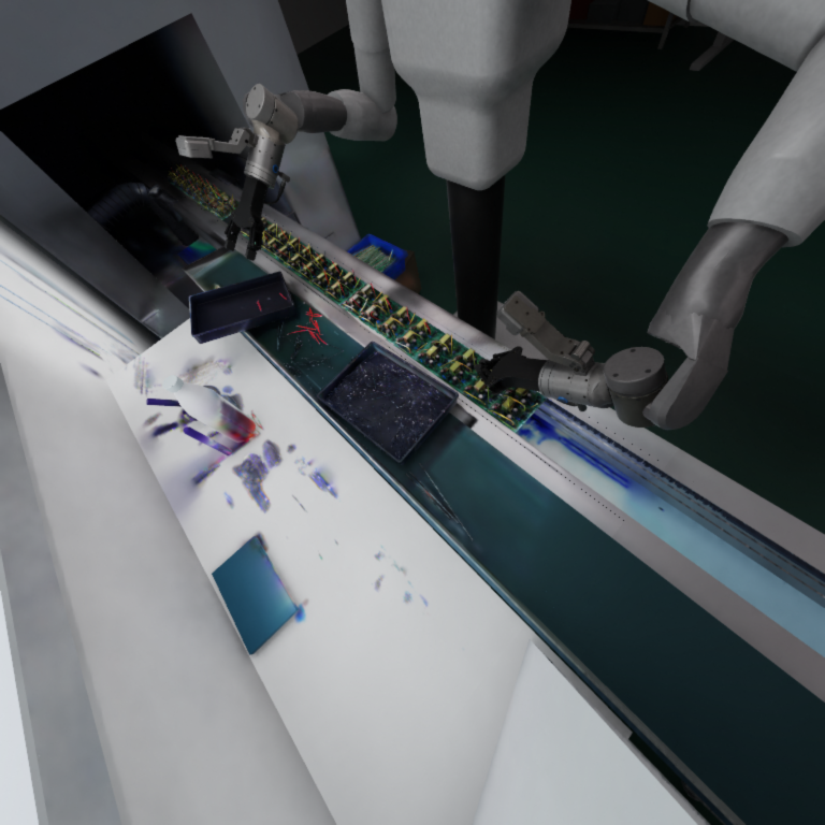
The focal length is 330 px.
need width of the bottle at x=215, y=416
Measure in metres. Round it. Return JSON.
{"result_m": 0.06}
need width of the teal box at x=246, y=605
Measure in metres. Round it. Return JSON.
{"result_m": 0.11}
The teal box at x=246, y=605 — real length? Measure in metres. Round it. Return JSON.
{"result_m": 0.17}
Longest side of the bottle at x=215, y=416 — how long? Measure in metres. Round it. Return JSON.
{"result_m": 0.22}
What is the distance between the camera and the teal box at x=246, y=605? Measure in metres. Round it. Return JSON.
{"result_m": 0.60}
